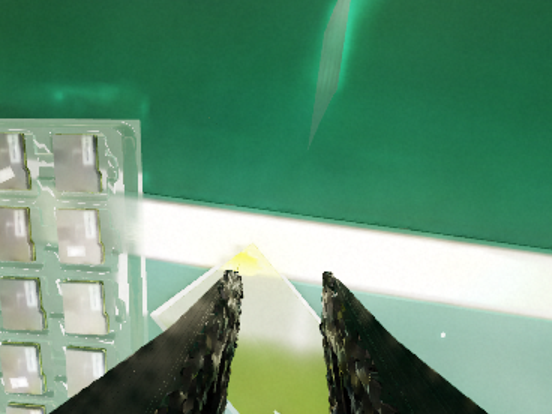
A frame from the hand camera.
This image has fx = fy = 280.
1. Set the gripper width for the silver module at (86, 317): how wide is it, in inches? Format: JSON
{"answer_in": 0.9}
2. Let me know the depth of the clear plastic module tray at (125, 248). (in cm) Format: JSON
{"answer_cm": 15.2}
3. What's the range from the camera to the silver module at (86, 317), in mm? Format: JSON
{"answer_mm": 157}
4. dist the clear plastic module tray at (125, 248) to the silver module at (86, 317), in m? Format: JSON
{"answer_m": 0.046}
